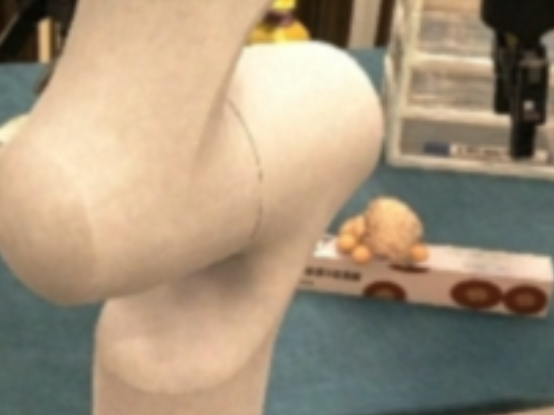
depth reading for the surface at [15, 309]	116 cm
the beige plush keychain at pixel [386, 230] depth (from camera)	119 cm
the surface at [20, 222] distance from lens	64 cm
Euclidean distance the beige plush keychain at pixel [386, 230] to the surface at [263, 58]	48 cm
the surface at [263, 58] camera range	73 cm
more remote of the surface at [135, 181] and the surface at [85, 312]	the surface at [85, 312]
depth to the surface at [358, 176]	76 cm
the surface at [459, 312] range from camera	123 cm
